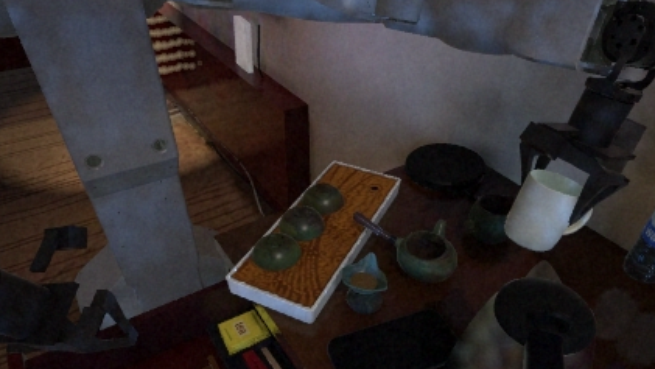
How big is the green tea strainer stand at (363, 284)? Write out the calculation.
Actual span: about 7.8 cm
Opposite edges: (353, 263), (376, 309)
Apparent span = sqrt((376 - 353)^2 + (309 - 263)^2) = 51 px
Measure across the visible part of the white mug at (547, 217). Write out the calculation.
Actual span: about 11.1 cm
Opposite edges: (532, 249), (567, 178)
Apparent span = sqrt((567 - 532)^2 + (249 - 178)^2) = 79 px
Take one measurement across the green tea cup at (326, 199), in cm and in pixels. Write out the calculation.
Actual span: about 7.2 cm
Opposite edges: (307, 190), (342, 207)
Apparent span = sqrt((342 - 307)^2 + (207 - 190)^2) = 39 px
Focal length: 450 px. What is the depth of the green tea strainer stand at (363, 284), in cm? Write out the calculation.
Depth = focal length * actual span / apparent span = 450 * 7.8 / 51 = 68.8 cm
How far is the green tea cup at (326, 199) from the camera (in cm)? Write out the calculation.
Depth = focal length * actual span / apparent span = 450 * 7.2 / 39 = 83.1 cm
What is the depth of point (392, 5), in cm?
78.4
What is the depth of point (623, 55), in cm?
47.7
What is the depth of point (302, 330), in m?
0.655
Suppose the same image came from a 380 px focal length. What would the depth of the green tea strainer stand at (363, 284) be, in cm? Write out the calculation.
Depth = focal length * actual span / apparent span = 380 * 7.8 / 51 = 58.1 cm
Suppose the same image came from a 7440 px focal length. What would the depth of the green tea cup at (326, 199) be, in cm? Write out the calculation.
Depth = focal length * actual span / apparent span = 7440 * 7.2 / 39 = 1373.5 cm
